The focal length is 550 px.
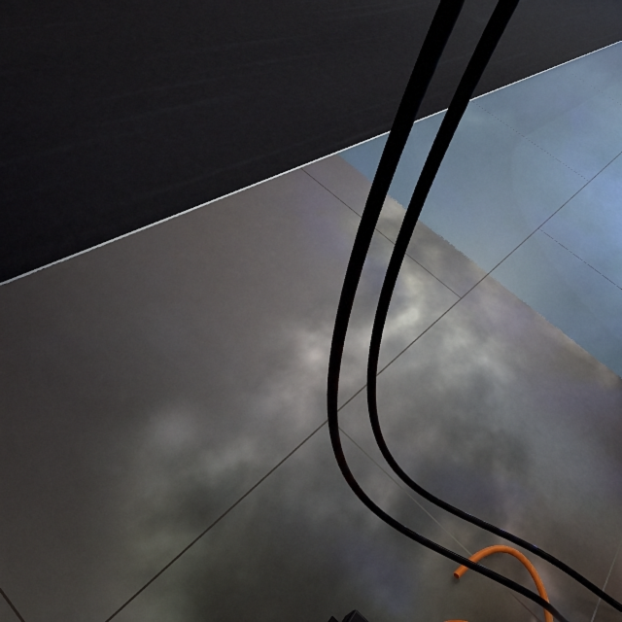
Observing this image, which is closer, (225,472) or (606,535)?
(225,472)

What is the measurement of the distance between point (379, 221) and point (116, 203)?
0.564 m

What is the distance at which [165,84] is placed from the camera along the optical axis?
1.341m

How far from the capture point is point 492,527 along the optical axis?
0.566 metres

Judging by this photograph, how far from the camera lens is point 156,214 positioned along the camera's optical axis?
1.035 m

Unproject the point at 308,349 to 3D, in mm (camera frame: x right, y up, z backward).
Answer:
(-4, -65, -936)

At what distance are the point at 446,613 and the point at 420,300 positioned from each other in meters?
0.574

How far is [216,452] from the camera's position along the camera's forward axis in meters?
0.762

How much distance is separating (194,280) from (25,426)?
360mm

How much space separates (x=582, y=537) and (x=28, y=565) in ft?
2.569

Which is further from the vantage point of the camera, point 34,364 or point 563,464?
point 563,464

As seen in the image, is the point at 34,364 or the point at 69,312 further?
the point at 69,312

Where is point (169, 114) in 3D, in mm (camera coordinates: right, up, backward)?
(-324, 451, -1263)

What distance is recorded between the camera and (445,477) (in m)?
0.855

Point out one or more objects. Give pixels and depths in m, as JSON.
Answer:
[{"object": "black cable", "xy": [390, 153], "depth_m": 0.207}]

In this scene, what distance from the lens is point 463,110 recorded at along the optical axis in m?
0.238

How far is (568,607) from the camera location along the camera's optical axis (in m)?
0.778

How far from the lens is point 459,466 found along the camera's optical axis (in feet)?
2.880
